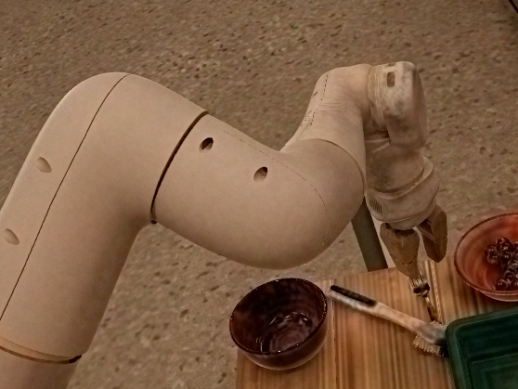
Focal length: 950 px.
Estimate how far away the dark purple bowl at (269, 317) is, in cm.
135.3
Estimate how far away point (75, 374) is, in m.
2.078
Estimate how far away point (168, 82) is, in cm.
291.3
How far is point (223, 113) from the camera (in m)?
2.701
